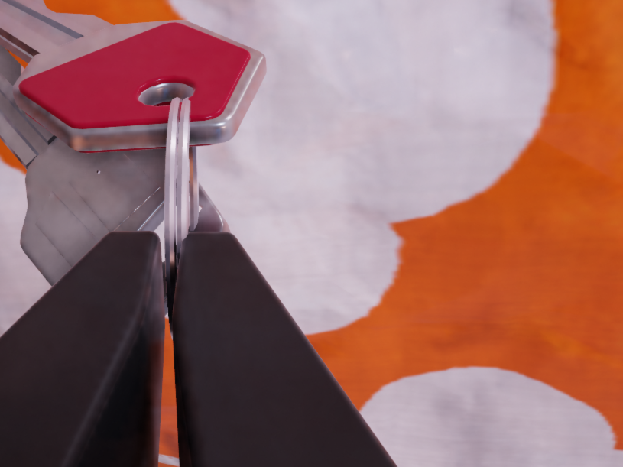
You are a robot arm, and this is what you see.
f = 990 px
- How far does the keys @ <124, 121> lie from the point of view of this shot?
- 3.2 inches
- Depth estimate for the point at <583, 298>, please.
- 8.3 inches
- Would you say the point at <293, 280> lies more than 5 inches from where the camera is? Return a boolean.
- True
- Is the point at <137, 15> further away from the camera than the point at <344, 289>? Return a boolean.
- False
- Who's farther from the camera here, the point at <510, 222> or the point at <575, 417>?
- The point at <575, 417>
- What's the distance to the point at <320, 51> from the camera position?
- 6.7 inches
